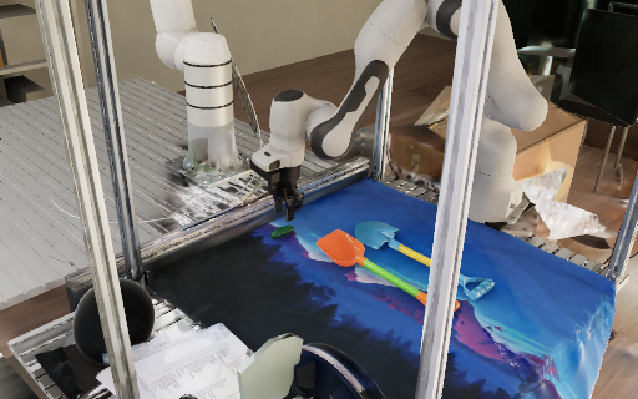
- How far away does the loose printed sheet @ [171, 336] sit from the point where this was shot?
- Approx. 1.3 m
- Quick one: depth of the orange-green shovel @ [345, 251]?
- Approx. 1.6 m
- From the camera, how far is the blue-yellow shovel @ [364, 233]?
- Approx. 1.7 m
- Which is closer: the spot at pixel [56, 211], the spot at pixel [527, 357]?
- The spot at pixel [527, 357]
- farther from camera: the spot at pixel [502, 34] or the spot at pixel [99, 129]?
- The spot at pixel [99, 129]
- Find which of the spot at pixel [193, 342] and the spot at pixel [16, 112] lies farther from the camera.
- The spot at pixel [16, 112]
